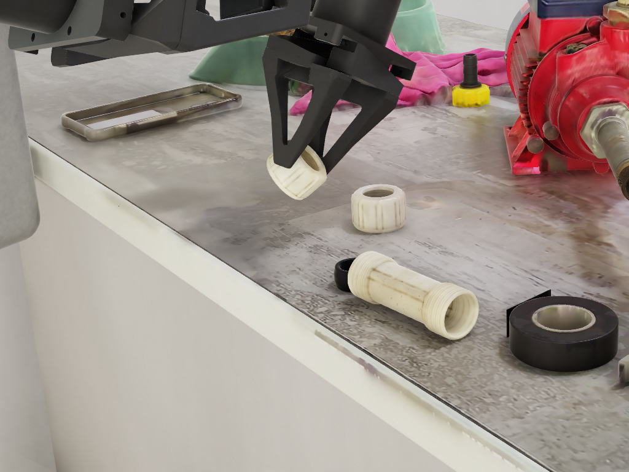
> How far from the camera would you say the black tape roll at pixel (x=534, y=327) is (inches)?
26.9
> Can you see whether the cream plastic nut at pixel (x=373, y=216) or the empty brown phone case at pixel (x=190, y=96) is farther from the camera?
empty brown phone case
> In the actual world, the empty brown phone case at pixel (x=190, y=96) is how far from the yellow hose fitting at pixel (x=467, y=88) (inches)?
11.4
